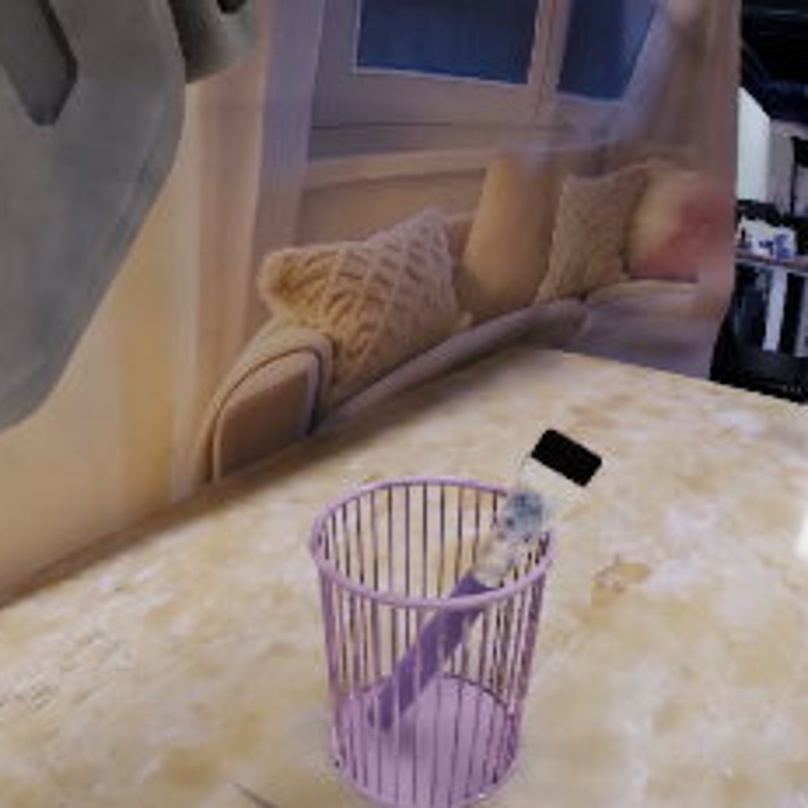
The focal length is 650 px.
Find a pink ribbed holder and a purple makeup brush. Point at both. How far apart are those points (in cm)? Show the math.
Pink ribbed holder: pixel (480, 743), depth ≈ 24.4 cm
Purple makeup brush: pixel (557, 484), depth ≈ 18.9 cm
Gap across the image ≈ 10.2 cm
Depth gap = 24.4 − 18.9 = 5.5 cm
Straight-line distance = √(gap across the image² + depth gap²) = √(10.2² + 5.5²) = 11.6 cm
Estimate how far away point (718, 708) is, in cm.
25.0
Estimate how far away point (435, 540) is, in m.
0.388
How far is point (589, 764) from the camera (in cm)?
23.2
